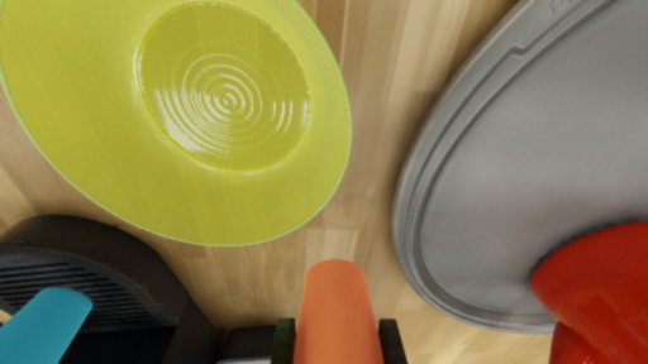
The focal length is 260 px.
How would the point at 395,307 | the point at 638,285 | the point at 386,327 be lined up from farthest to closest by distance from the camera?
the point at 395,307 > the point at 638,285 > the point at 386,327

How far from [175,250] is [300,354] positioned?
153mm

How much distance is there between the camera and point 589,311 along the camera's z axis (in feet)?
0.579

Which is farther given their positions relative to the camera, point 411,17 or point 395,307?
point 395,307

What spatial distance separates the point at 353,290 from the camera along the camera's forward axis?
4.56 inches

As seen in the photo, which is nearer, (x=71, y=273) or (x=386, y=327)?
(x=386, y=327)

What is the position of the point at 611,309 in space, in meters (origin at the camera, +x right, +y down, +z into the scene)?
(0.186, 0.082, 0.166)

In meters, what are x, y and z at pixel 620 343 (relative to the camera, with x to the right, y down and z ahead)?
(0.185, 0.100, 0.160)

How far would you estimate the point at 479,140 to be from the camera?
0.149 m

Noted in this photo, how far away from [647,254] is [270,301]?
283 millimetres

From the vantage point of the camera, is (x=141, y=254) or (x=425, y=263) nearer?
(x=141, y=254)

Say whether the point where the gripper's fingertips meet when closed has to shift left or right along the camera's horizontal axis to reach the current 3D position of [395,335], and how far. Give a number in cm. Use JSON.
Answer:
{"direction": "right", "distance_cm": 2.2}

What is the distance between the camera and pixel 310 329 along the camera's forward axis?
0.339 feet

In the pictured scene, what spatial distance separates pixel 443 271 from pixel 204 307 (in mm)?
228

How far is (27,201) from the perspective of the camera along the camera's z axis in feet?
0.570

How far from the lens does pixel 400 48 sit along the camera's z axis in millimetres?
123

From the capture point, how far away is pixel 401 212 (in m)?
0.167

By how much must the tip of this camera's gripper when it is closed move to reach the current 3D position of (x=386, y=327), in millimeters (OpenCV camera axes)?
(19, -7, -10)

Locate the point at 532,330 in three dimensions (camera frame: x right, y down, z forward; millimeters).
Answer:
(214, 153, 265)

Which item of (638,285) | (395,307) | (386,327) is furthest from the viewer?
(395,307)

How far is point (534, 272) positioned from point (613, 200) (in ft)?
0.254

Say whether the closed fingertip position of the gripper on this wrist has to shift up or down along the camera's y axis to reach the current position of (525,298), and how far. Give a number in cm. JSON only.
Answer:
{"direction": "down", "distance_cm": 4.7}

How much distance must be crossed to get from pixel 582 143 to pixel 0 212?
38.0 cm

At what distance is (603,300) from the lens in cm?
17.1

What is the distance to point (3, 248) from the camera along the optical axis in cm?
15.6

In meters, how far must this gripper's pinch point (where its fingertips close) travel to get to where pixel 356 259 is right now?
0.103

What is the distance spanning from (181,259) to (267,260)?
0.230 ft
